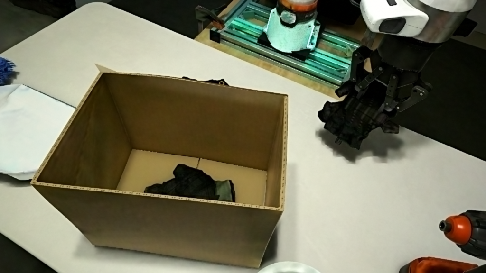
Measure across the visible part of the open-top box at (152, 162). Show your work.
True size ~ 28.5 cm
Edge pixels: (52, 146), (285, 185)
Apparent size = sqrt((285 - 52)**2 + (185 - 146)**2) = 236 px
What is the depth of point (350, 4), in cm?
106.8
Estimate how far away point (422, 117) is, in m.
1.97
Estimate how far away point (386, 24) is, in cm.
40.7
